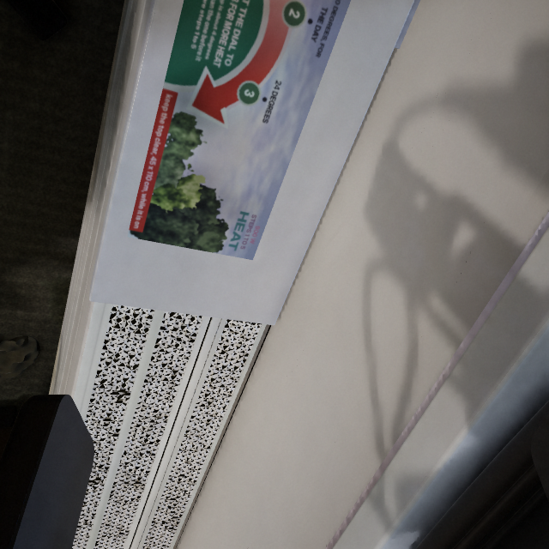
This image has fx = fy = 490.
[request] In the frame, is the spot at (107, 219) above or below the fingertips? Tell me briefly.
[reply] The spot at (107, 219) appears above the fingertips in the frame.
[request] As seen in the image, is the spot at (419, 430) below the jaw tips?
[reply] Yes.
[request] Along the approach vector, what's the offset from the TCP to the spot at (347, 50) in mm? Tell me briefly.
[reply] Estimated 201 millimeters.
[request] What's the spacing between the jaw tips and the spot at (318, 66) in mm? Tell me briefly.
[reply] 197 millimeters.
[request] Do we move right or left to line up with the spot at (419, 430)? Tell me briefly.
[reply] Right, no doubt.
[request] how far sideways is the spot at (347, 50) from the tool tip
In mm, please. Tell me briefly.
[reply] Close to 31 millimeters to the right.
